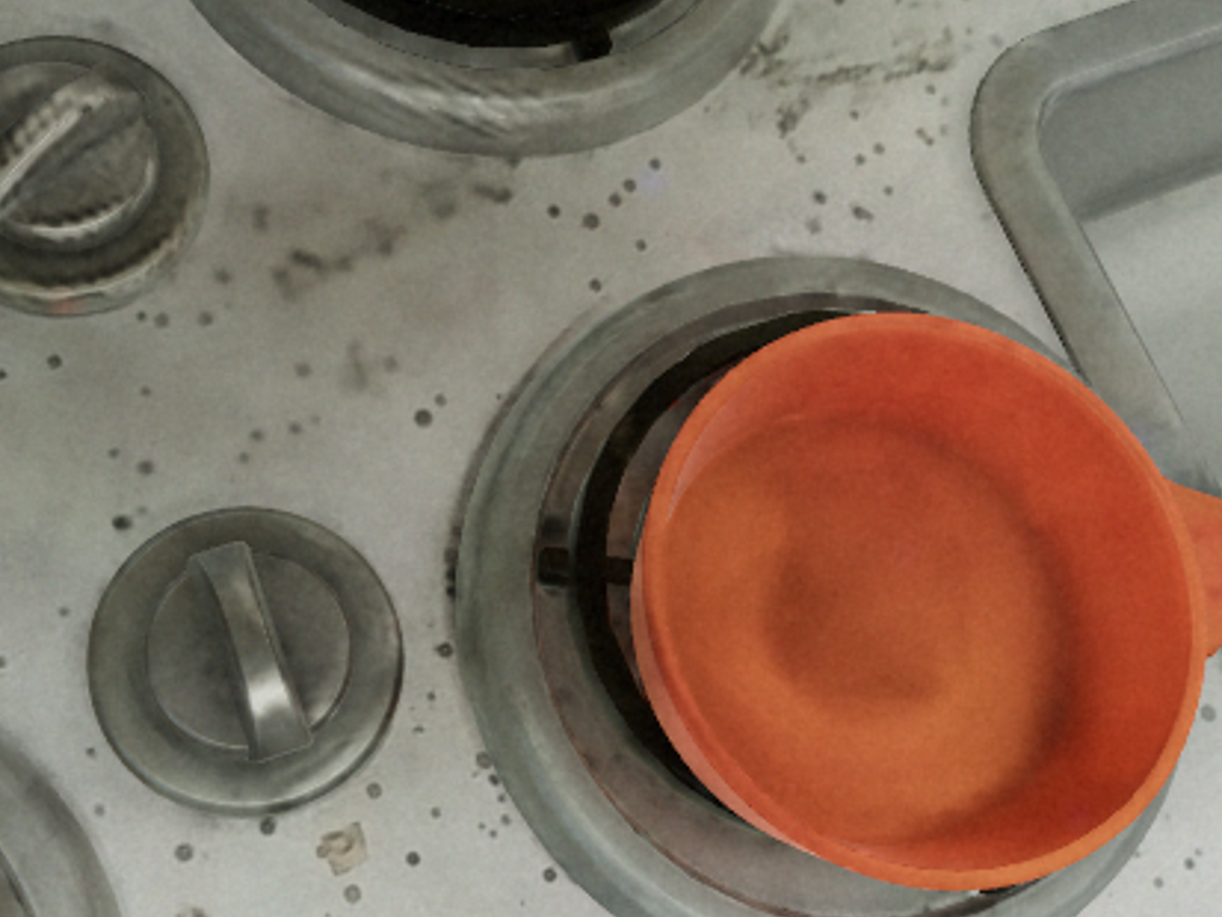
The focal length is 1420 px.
the hob knob at column 223, row 661 depth value ... 23 centimeters
object width the hob knob at column 223, row 661 ... 3 centimeters
the orange pot at column 930, row 560 distance from viewpoint ... 24 centimeters
